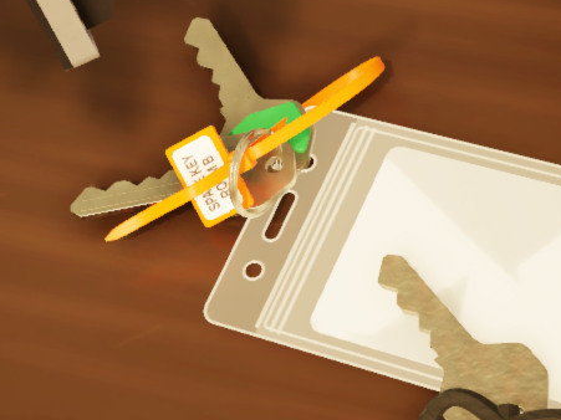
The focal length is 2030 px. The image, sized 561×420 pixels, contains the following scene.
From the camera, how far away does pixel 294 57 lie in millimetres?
506

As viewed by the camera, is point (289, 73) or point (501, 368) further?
point (289, 73)

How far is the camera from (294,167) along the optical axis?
18.92 inches

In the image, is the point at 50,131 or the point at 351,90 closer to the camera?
the point at 351,90

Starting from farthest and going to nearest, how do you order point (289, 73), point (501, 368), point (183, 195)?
point (289, 73), point (183, 195), point (501, 368)

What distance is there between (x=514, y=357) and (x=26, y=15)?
0.569 ft

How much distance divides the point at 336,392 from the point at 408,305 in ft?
0.083

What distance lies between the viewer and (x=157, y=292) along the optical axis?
48.0 centimetres

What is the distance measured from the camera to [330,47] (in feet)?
1.656

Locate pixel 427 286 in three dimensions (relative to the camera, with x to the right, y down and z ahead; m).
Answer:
(0.033, 0.017, 0.455)

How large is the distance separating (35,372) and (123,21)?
0.333 feet

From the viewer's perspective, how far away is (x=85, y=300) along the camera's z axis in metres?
0.485

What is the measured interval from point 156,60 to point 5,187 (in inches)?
1.97

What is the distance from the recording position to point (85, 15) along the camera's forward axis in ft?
1.190

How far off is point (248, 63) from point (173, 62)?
20 mm

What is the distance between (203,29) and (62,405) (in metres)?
0.104

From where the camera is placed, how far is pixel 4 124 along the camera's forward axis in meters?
0.519

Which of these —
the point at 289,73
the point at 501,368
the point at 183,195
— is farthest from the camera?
the point at 289,73

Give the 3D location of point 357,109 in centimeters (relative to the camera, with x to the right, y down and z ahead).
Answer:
(1.9, -2.4, 49.3)

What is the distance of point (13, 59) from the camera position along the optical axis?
0.530m

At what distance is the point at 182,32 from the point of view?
520 millimetres

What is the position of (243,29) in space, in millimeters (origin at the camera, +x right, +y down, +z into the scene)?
(-9, -46, 515)
